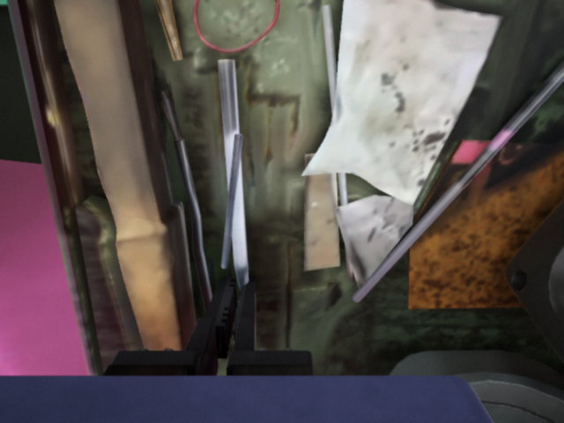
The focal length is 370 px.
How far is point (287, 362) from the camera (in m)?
0.110
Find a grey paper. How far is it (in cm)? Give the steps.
Pixel: (367, 229)
Edge pixels: (346, 248), (408, 229)
Apparent span = sqrt((408 - 346)^2 + (248 - 229)^2) = 65 px
Real span: about 3.1 cm
Distance from the camera = focal length * real span / apparent span = 370 * 3.1 / 65 = 17.6 cm
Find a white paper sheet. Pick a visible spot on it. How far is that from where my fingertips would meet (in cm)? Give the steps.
Where the fingertips would meet: pixel (238, 291), depth: about 18.0 cm
White paper sheet: pixel (405, 131), depth: about 15.2 cm
Forward = object depth - fingertip depth = 15.2 - 18.0 = -2.8 cm
Right of the fingertips: about 7.2 cm
Down from the fingertips: about -7.2 cm
Straight-line distance = sqrt(forward^2 + right^2 + down^2) = sqrt((-2.8)^2 + 7.2^2 + (-7.2)^2) = 10.6 cm
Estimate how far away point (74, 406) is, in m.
0.090
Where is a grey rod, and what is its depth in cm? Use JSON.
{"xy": [545, 88], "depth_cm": 14.3}
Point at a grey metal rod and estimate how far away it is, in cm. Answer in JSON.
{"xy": [228, 92], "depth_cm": 14.1}
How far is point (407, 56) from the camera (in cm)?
13.9
